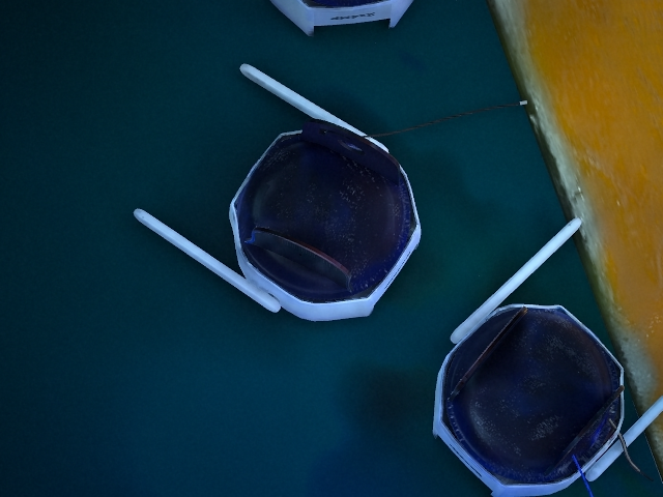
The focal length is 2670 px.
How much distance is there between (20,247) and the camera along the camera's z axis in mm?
1827

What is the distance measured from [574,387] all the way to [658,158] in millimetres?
199

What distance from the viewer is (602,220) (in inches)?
71.99

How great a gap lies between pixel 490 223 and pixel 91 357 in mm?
288

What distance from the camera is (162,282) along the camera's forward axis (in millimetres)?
1824

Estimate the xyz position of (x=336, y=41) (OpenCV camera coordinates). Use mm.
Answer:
(3, -144, 1856)

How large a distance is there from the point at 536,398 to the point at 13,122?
1.359 feet

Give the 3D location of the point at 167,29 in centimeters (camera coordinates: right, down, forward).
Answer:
(-11.4, -15.3, 185.7)

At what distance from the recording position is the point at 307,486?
5.903ft

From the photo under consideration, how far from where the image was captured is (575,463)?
173.9 centimetres

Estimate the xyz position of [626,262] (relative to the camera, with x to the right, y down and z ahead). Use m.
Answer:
(0.202, 0.010, 1.824)

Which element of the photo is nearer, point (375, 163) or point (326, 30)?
point (375, 163)

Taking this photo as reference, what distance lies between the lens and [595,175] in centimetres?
183.4

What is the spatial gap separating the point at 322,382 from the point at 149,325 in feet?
0.41

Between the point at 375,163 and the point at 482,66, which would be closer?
the point at 375,163

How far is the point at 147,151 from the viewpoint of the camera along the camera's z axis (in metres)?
1.84

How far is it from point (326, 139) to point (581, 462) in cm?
26.9

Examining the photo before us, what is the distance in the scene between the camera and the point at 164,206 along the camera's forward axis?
1.83m

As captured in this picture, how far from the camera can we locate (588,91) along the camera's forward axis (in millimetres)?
1846

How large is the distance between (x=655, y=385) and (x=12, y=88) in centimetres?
48.7
